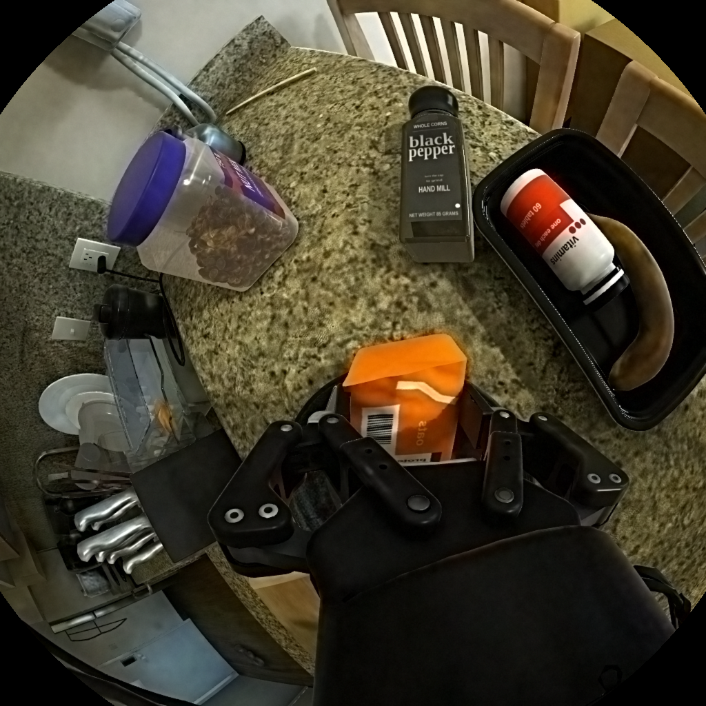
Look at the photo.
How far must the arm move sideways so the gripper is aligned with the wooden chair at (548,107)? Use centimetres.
20.6 centimetres right

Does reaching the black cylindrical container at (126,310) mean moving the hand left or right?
left

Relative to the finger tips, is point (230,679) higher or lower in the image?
lower

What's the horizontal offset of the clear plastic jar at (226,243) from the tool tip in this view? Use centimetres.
14.6 centimetres left

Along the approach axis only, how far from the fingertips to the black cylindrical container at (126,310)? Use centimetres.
approximately 20.4 centimetres

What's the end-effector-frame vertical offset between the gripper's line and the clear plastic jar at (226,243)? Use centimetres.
9.7 centimetres up

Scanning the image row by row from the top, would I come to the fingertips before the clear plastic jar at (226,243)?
no

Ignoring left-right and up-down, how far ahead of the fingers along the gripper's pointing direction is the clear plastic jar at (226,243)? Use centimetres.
approximately 10.4 centimetres

